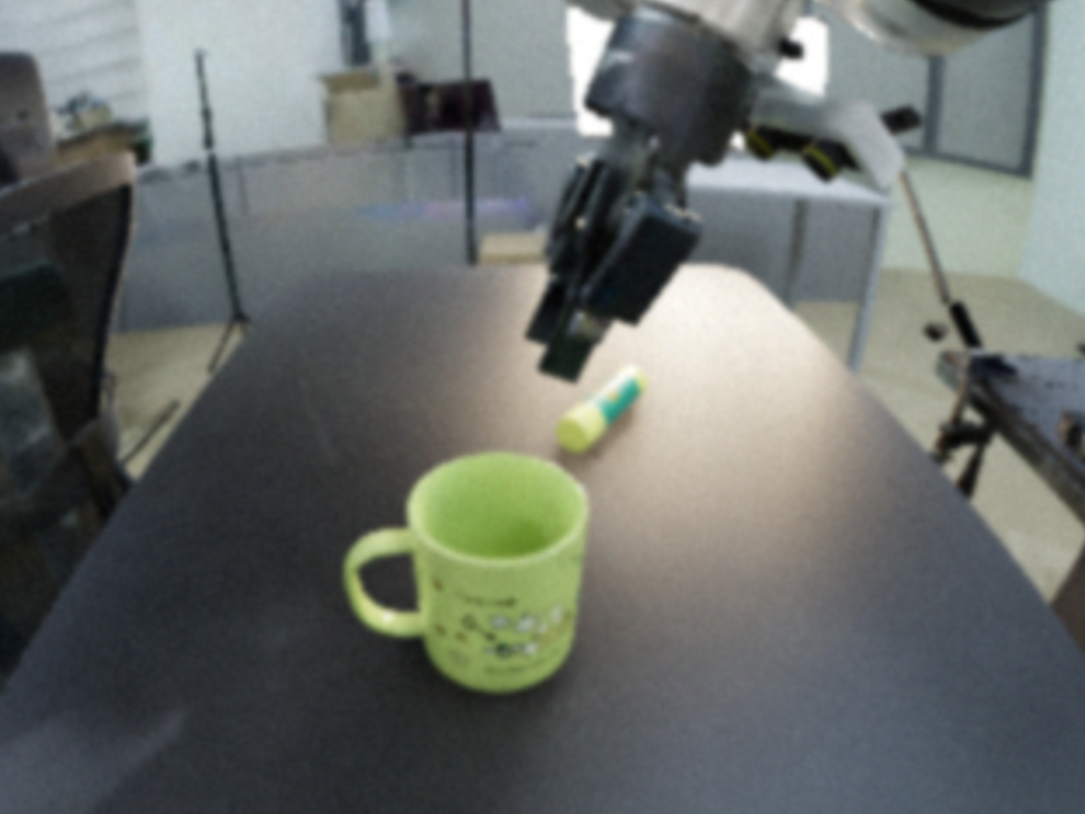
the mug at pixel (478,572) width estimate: 0.111m
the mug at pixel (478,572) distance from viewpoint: 0.271m
